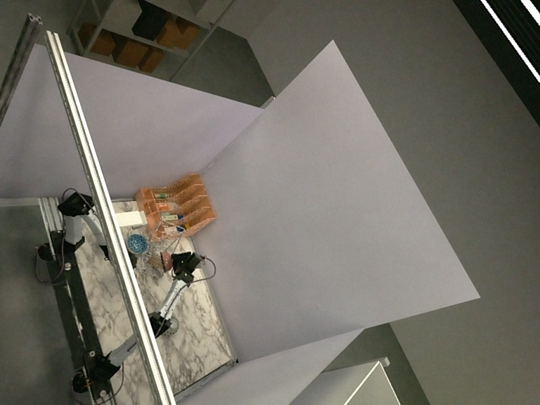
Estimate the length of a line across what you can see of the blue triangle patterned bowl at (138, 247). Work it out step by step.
Actual size ≈ 10.9 cm
Edge pixels: (126, 243), (146, 243)
Apparent size = 146 - 126 = 20 px
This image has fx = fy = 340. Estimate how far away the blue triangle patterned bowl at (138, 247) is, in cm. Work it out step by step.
Depth = focal length × actual size / apparent size = 340 × 10.9 / 20 = 185.3 cm
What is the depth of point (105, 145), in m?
1.55
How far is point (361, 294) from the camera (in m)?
1.57
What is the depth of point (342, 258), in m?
1.62
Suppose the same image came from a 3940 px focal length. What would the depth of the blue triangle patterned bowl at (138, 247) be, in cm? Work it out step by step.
Depth = focal length × actual size / apparent size = 3940 × 10.9 / 20 = 2147.3 cm
